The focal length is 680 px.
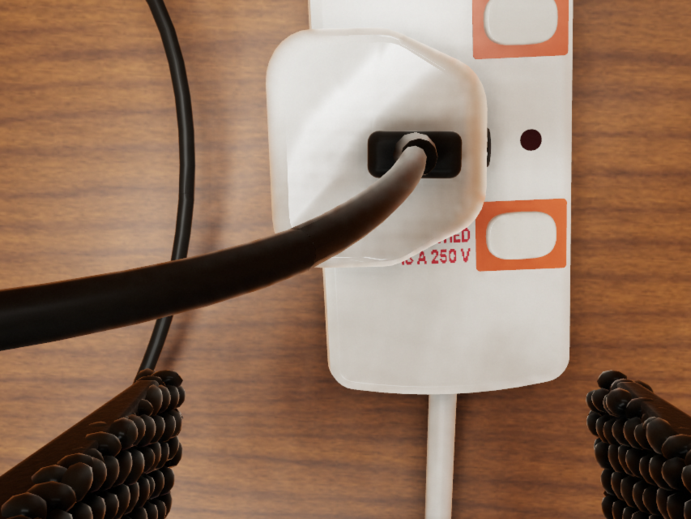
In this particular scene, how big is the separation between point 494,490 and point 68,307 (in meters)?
0.193

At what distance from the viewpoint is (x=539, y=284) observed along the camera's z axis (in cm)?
17.2

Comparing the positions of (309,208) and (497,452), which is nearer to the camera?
(309,208)

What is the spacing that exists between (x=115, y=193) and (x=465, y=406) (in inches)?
4.82

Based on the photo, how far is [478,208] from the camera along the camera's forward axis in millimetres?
147

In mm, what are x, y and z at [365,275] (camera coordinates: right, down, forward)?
(5, 4, 173)

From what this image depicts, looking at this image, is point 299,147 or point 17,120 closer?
point 299,147

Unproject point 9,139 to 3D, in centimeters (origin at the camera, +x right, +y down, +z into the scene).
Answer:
(-9.6, -3.4, 19.9)

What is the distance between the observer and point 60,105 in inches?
7.75

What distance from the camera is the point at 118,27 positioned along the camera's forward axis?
19.2 centimetres

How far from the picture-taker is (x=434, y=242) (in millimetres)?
143

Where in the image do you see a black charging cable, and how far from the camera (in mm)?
[19, 315], 44 mm

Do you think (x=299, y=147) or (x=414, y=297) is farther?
(x=414, y=297)

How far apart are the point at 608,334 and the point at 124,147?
0.503ft

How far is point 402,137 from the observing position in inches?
4.44

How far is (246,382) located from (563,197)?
10.8cm

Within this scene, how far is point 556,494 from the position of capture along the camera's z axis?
0.213m

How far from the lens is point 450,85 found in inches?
5.32
